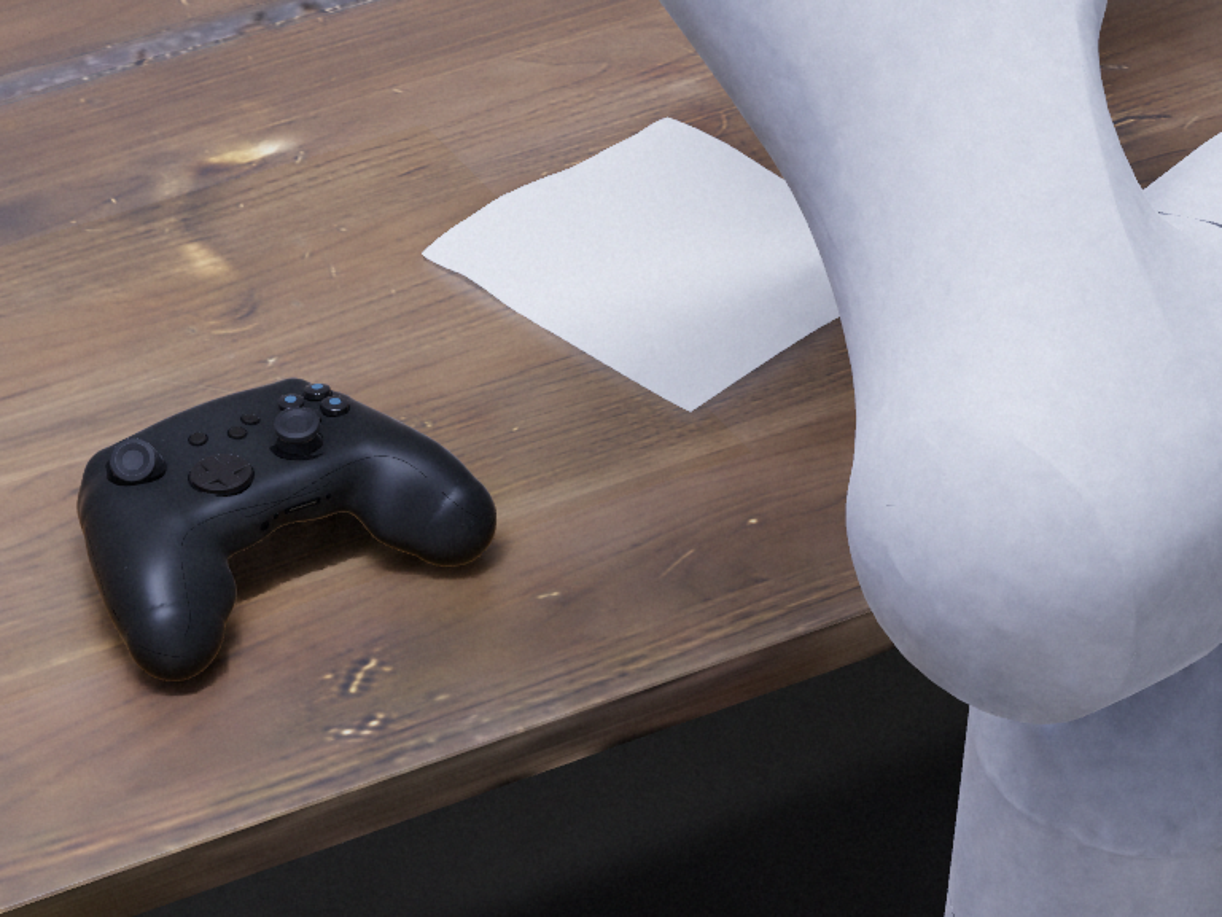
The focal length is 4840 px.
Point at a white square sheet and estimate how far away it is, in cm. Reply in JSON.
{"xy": [570, 253], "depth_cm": 197.9}
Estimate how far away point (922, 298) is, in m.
1.292
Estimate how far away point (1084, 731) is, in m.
1.392
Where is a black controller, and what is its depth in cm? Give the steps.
Pixel: (164, 548)
Edge pixels: (95, 582), (435, 441)
Apparent size = √((435 - 95)² + (582 - 441)²) = 368 px
Physical size ≈ 14.2 cm
Distance from the camera = focal length × physical size / apparent size = 4840 × 14.2 / 368 = 186.8 cm
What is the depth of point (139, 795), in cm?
170.7
